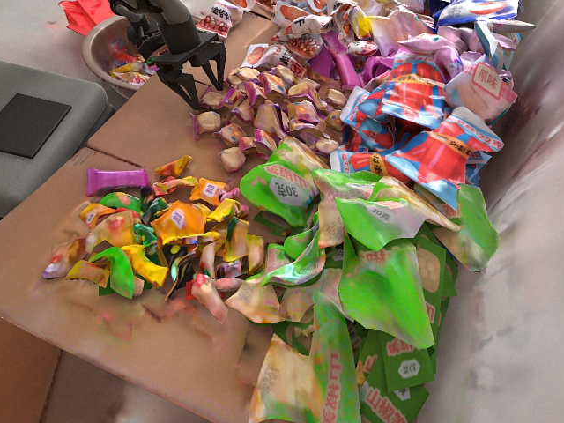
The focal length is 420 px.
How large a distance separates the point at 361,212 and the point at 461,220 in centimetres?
15.5

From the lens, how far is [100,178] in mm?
658

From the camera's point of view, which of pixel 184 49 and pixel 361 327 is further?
pixel 184 49

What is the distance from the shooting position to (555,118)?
68.8 cm

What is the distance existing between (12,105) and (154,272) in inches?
33.42

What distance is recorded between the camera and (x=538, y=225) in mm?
490

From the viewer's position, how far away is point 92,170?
663 mm

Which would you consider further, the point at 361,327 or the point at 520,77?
the point at 520,77

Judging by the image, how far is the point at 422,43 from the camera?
73.9 centimetres

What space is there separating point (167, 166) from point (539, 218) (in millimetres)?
528

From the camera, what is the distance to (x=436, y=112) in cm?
69.0

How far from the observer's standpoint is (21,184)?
98.8 centimetres

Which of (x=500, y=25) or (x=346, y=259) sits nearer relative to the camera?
(x=346, y=259)

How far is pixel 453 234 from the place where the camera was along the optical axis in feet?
1.83

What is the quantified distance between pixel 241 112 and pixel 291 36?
0.21 metres

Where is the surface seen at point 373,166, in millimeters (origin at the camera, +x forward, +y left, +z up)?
(660, -143, 71)

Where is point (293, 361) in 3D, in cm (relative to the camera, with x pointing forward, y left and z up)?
(49.7, -1.4, -17.7)
